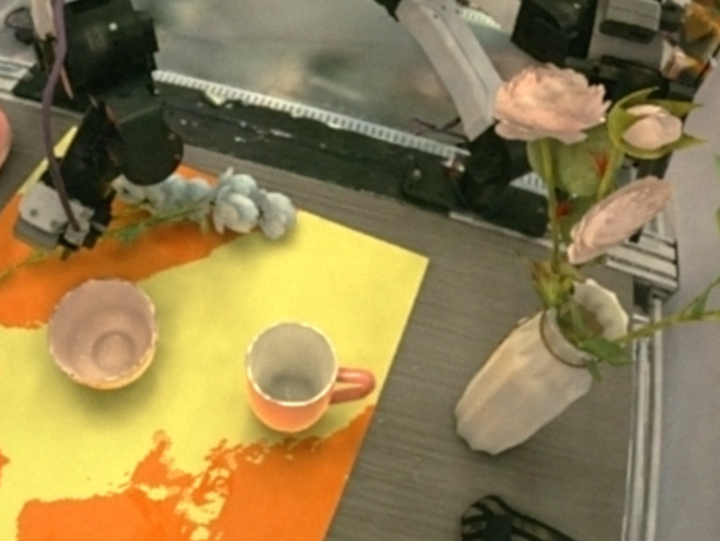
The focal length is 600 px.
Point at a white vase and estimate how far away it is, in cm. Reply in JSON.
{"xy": [523, 377], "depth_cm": 46.3}
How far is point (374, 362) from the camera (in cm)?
64.2
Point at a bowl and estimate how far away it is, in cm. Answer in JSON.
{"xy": [103, 348], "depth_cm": 59.8}
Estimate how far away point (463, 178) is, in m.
0.752
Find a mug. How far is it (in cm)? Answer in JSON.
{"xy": [286, 386], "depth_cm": 60.7}
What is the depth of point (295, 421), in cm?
52.3
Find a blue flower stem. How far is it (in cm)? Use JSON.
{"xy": [158, 198], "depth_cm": 67.0}
